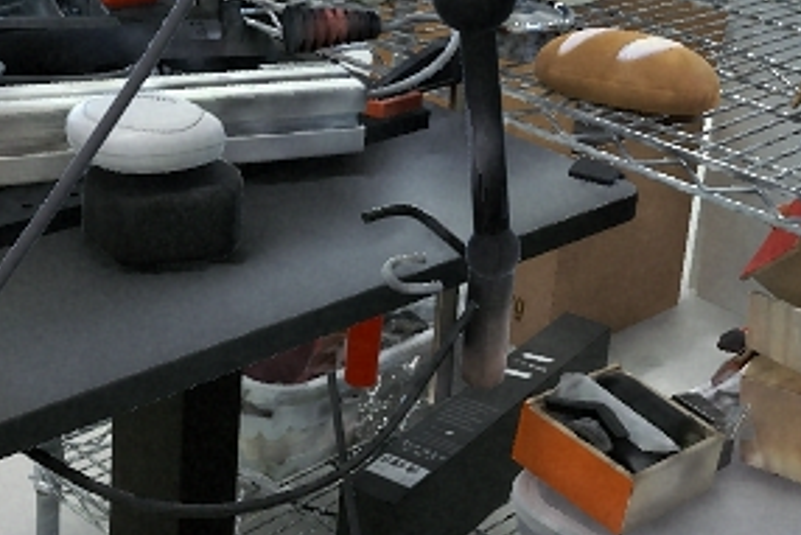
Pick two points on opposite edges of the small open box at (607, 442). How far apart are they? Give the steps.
Actual size: about 16.5 cm
Opposite edges: (537, 394), (690, 498)
Size in the image = sqrt((690 - 537)^2 + (498 - 394)^2) = 185 px
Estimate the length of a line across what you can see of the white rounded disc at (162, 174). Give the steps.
Actual size: about 8.2 cm
Opposite edges: (162, 92), (162, 265)
Size in the image = 265 - 92 = 173 px
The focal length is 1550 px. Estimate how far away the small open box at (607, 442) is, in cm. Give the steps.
Distance from the camera = focal length * actual size / size in the image = 1550 * 16.5 / 185 = 138.2 cm
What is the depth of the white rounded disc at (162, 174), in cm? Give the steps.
Distance from the camera = focal length * actual size / size in the image = 1550 * 8.2 / 173 = 73.5 cm
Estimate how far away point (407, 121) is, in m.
0.924
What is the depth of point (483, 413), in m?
1.611
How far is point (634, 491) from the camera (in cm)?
131.6
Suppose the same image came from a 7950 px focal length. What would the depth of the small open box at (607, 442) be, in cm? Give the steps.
Distance from the camera = focal length * actual size / size in the image = 7950 * 16.5 / 185 = 709.1 cm
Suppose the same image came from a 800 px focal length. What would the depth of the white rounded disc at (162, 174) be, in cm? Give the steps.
Distance from the camera = focal length * actual size / size in the image = 800 * 8.2 / 173 = 37.9 cm
